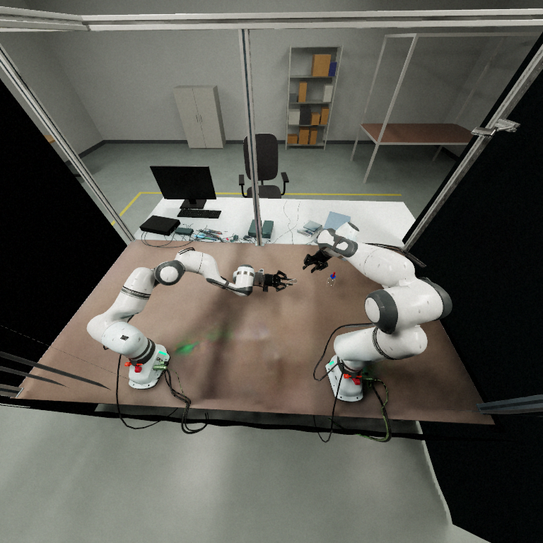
the screen seen at (174, 184) depth from viewpoint: 6.4 feet
the spot at pixel (172, 307) camera depth: 4.3 feet
true distance the spot at pixel (341, 384) to the spot at pixel (327, 486): 3.0 feet
deeper of the spot at pixel (531, 80) and the keyboard seen at (187, 213): the keyboard seen at (187, 213)
the computer seen at (159, 225) depth from viewpoint: 6.0 feet
the spot at pixel (409, 225) camera range: 6.2 feet
the spot at pixel (409, 225) ↔ the computer seen at (159, 225) distance: 7.8 feet
direct distance the keyboard seen at (187, 213)–the screen seen at (174, 184): 1.0 feet
